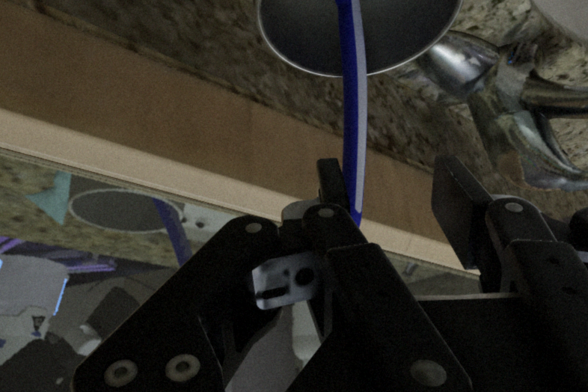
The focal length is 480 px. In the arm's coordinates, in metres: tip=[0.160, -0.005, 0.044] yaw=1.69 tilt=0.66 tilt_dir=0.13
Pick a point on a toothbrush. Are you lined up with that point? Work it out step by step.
Toothbrush: at (355, 165)
Going straight down, the gripper lands at: (362, 30)
Error right in the image: about -0.006 m
Error up in the image: about -0.025 m
Image right, in the arm's axes = (cos(yaw), sin(yaw)) = (cos(1.69), sin(1.69)) = (-0.119, 0.993)
Image up, in the arm's axes = (-sin(yaw), cos(yaw)) = (-0.993, -0.119)
Move = error right * image right + error up * image up = -0.006 * (-0.119, 0.993) + (-0.025) * (-0.993, -0.119) = (0.026, -0.003) m
Goal = tip + move = (0.160, -0.005) + (0.026, -0.003) = (0.186, -0.008) m
Distance to move = sqrt(0.026^2 + (-0.003)^2) = 0.026 m
Lined up (within 0.02 m)? 0.026 >= 0.02, so no
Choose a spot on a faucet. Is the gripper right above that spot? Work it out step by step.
Faucet: at (533, 158)
Going straight down, the gripper lands at: (362, 30)
Error right in the image: about 0.127 m
Error up in the image: about -0.134 m
Image right, in the arm's axes = (cos(yaw), sin(yaw)) = (cos(1.69), sin(1.69)) = (-0.119, 0.993)
Image up, in the arm's axes = (-sin(yaw), cos(yaw)) = (-0.993, -0.119)
Move = error right * image right + error up * image up = 0.127 * (-0.119, 0.993) + (-0.134) * (-0.993, -0.119) = (0.118, 0.142) m
Goal = tip + move = (0.160, -0.005) + (0.118, 0.142) = (0.278, 0.137) m
Distance to move = sqrt(0.118^2 + 0.142^2) = 0.185 m
Lined up (within 0.02 m)? 0.185 >= 0.02, so no
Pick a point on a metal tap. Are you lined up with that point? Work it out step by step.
Metal tap: at (451, 61)
Going straight down, the gripper lands at: (362, 30)
Error right in the image: about 0.085 m
Error up in the image: about -0.122 m
Image right, in the arm's axes = (cos(yaw), sin(yaw)) = (cos(1.69), sin(1.69)) = (-0.119, 0.993)
Image up, in the arm's axes = (-sin(yaw), cos(yaw)) = (-0.993, -0.119)
Move = error right * image right + error up * image up = 0.085 * (-0.119, 0.993) + (-0.122) * (-0.993, -0.119) = (0.111, 0.099) m
Goal = tip + move = (0.160, -0.005) + (0.111, 0.099) = (0.271, 0.094) m
Distance to move = sqrt(0.111^2 + 0.099^2) = 0.149 m
Lined up (within 0.02 m)? 0.149 >= 0.02, so no
